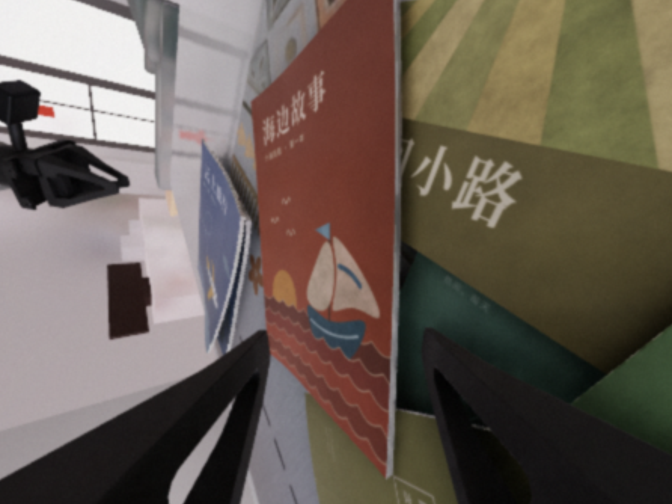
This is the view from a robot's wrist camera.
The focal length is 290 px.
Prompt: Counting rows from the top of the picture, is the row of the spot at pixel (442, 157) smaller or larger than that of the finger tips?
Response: smaller

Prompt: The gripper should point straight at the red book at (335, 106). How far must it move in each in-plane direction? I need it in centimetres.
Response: 0.5 cm to the left; 8.7 cm up

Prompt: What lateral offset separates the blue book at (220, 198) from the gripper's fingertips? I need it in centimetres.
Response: 14.2 cm to the left

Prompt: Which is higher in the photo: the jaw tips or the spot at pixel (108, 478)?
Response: the jaw tips

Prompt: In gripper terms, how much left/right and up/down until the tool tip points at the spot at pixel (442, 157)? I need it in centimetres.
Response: 3.7 cm to the right; 6.6 cm up

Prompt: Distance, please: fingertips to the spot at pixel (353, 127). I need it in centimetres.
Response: 10.4 cm

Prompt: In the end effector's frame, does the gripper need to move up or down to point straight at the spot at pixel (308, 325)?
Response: down

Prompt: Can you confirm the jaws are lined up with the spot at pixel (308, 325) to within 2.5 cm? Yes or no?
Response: no

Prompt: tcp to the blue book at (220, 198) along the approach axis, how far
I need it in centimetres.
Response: 24.2 cm

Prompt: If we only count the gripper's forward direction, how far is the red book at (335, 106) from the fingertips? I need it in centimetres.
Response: 8.8 cm

